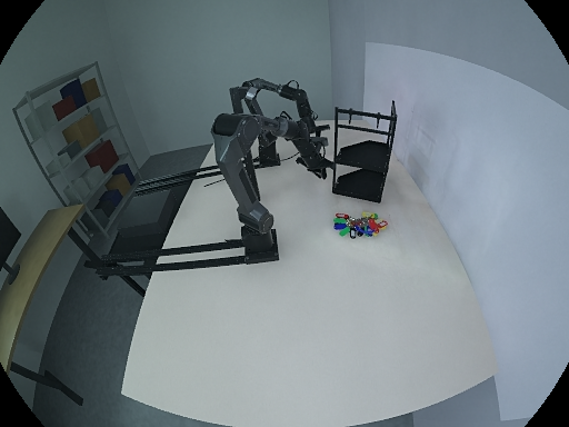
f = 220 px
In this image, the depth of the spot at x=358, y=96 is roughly 163.9cm.
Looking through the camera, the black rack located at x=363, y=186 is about 95.6cm away.
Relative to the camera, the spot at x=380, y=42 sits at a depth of 98.0cm.
